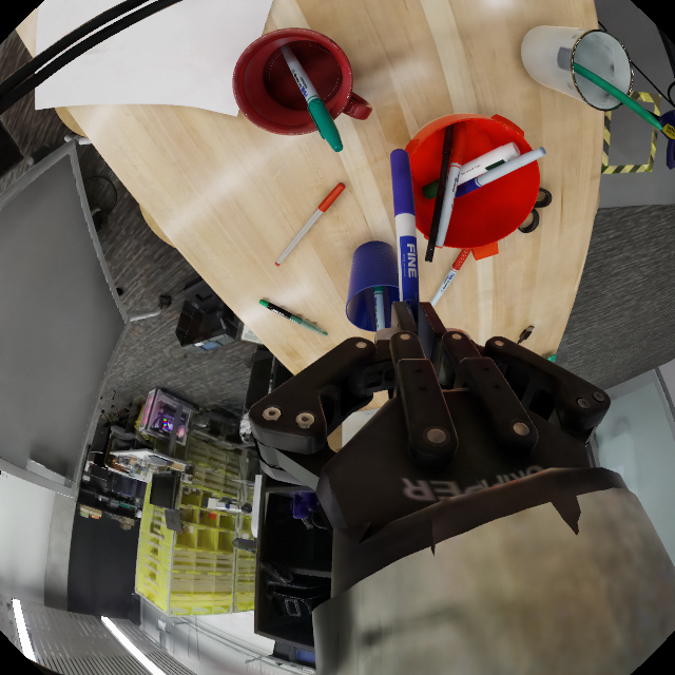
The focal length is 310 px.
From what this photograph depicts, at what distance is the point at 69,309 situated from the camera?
3.341 feet

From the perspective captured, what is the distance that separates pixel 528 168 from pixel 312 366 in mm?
283

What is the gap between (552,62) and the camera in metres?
0.134

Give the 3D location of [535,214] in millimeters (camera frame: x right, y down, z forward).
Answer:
(254, -158, 317)

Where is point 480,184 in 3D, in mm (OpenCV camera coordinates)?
(144, -155, 261)

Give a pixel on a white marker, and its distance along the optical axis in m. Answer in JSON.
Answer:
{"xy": [496, 172], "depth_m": 0.234}

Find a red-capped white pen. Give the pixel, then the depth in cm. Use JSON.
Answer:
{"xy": [451, 178], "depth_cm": 25.6}

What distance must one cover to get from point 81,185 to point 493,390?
1567mm

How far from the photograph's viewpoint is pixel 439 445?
0.223 feet

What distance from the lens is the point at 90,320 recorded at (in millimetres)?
1211

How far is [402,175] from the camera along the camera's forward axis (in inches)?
6.38

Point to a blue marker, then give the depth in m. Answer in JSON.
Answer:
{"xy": [404, 234], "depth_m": 0.162}

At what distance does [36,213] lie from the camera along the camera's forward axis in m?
0.675

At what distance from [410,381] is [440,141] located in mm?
292

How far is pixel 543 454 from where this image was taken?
6.8 centimetres

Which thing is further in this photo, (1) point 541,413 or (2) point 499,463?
(1) point 541,413

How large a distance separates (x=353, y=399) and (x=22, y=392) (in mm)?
1374

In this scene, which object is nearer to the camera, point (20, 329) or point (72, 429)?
point (20, 329)

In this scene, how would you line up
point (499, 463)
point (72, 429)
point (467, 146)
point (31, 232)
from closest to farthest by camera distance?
point (499, 463) < point (467, 146) < point (31, 232) < point (72, 429)

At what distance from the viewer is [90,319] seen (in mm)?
1209
